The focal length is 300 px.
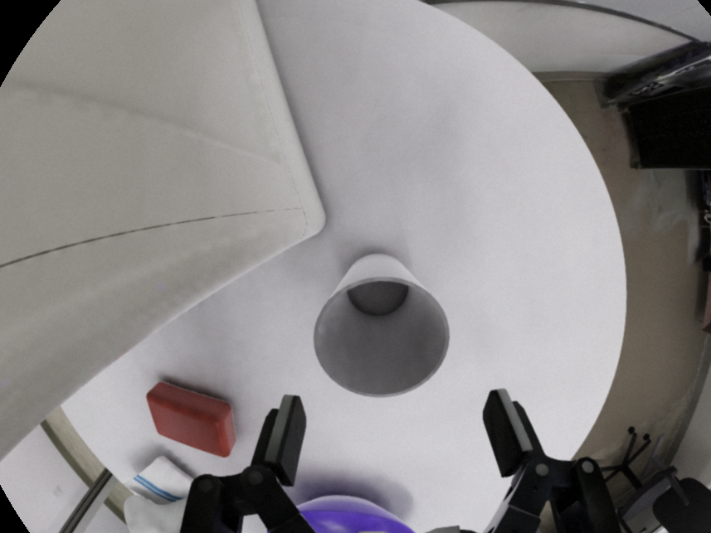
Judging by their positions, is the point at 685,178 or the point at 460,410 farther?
the point at 685,178

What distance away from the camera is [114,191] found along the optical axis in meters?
0.04

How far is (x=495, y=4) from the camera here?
0.34m

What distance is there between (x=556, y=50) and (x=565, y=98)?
0.38 meters

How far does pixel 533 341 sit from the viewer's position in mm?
239

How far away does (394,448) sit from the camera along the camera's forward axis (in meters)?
0.27

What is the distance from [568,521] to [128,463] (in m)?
0.61

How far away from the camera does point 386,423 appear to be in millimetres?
266

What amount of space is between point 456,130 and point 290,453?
233 millimetres

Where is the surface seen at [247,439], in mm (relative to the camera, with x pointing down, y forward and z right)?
(196, 283, -128)

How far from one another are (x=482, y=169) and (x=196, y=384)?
34.5cm

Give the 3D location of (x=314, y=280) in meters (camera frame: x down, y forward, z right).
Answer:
(0.011, 0.237, -0.034)

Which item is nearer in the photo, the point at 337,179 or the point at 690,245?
the point at 337,179

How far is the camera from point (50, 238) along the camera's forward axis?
23 mm

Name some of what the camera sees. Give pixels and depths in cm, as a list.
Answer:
- cup (372, 338): 20.0 cm
- red rectangular block (179, 409): 23.8 cm

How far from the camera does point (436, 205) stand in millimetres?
219

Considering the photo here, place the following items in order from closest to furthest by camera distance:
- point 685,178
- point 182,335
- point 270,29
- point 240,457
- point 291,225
point 291,225, point 270,29, point 182,335, point 240,457, point 685,178

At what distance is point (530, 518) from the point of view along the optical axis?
5.2 centimetres
